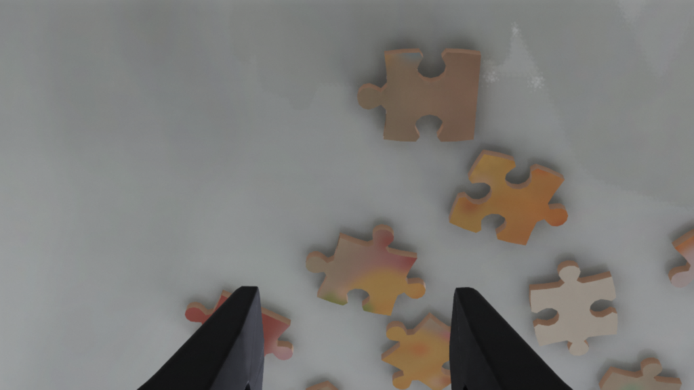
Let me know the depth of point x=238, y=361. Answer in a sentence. In this image, the depth of point x=238, y=361 is roughly 0.097 m.
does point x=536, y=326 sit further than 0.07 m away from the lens Yes.
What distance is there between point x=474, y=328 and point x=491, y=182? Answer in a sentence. From point x=474, y=328 to point x=491, y=182 it is 0.058 m.
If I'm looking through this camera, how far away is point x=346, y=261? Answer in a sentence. The estimated depth of point x=346, y=261 from the camera is 0.163 m.
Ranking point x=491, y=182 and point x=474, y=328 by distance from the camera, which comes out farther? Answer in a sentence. Of point x=491, y=182 and point x=474, y=328, the more remote from the camera is point x=491, y=182.
